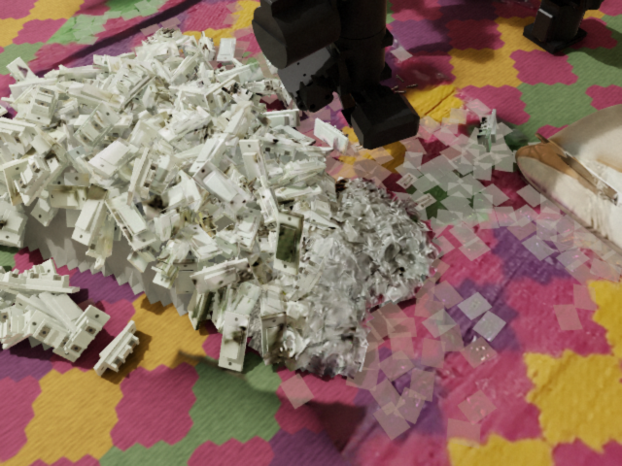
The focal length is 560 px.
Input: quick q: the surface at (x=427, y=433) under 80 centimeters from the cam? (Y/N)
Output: Y
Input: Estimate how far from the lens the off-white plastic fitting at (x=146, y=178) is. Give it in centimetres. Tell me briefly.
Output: The range from the camera to the off-white plastic fitting at (x=146, y=178) is 52.0 centimeters.
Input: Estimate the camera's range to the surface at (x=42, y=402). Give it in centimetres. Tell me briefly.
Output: In camera coordinates, the surface at (x=42, y=402) has a depth of 52.3 centimeters.
